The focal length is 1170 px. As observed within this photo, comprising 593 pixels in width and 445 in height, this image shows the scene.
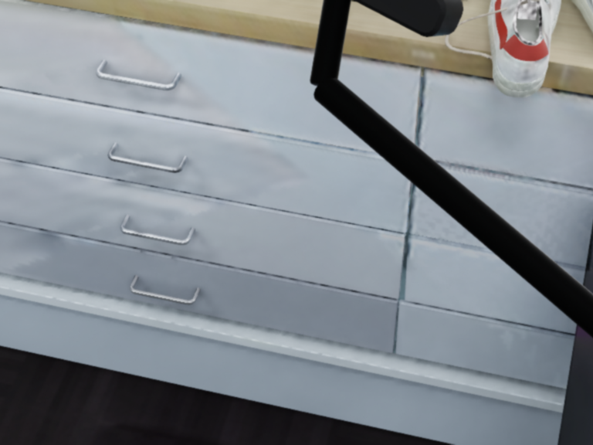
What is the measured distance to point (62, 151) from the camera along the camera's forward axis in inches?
69.02

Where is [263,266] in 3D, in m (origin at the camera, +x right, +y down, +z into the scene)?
(-0.051, 0.069, 1.819)

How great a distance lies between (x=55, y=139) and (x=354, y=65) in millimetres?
502

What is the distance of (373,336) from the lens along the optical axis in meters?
1.868

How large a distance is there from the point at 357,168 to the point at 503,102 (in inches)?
9.56

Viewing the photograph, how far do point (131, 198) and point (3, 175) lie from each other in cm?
21.2

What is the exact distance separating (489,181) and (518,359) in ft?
1.215

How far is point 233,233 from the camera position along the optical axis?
1.783 meters

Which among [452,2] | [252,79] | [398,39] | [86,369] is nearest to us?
[452,2]

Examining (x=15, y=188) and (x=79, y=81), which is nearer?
(x=79, y=81)

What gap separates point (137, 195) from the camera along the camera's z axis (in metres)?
1.780

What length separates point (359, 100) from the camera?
2.724 feet

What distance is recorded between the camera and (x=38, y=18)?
158.0cm

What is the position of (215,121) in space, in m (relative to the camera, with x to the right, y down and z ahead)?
(-0.113, -0.140, 1.629)

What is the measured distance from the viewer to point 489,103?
1482mm

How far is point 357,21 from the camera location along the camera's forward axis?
4.813ft

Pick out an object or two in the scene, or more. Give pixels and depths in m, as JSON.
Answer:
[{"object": "drawer", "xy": [116, 206], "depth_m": 1.809}]

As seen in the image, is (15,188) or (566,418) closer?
(566,418)
